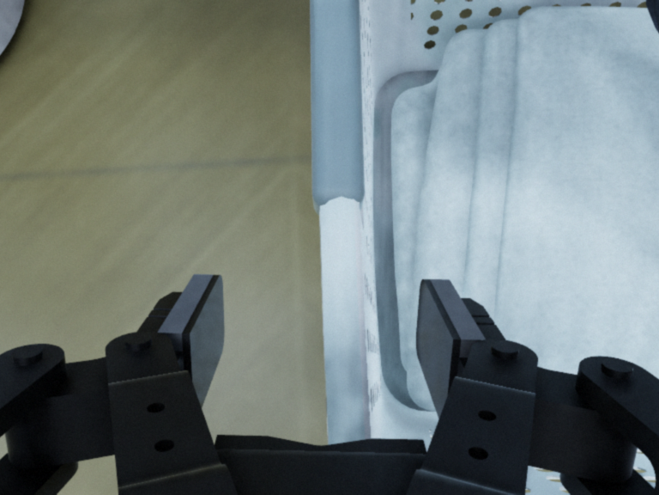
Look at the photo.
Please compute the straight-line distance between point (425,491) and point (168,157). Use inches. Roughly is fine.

13

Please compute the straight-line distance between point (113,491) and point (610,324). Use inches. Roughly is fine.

10

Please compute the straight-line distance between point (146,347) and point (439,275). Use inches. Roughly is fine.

8

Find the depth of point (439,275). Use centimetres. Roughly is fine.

29

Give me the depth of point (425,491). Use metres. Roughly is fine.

0.06

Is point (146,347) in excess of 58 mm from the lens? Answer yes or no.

yes

